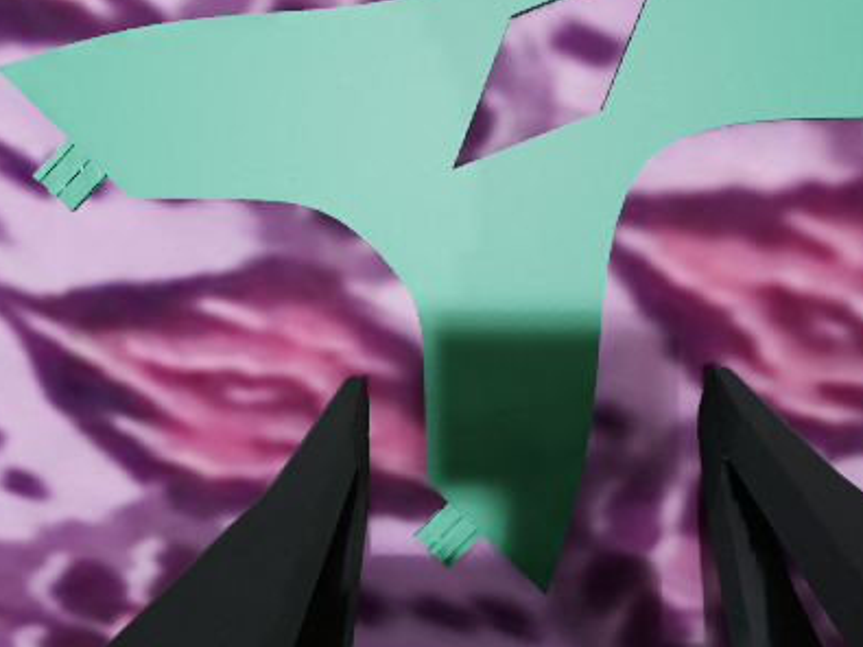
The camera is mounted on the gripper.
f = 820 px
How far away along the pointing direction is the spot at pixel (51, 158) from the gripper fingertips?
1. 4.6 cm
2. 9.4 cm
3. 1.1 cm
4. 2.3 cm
4.
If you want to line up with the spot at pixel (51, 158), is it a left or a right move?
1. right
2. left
2.
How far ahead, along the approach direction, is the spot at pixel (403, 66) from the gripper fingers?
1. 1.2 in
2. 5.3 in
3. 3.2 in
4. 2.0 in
1.
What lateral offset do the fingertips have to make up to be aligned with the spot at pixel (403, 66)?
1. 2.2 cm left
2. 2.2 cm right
1.
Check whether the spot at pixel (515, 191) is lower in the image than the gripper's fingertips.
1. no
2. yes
1.
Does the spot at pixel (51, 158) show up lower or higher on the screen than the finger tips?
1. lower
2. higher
2.
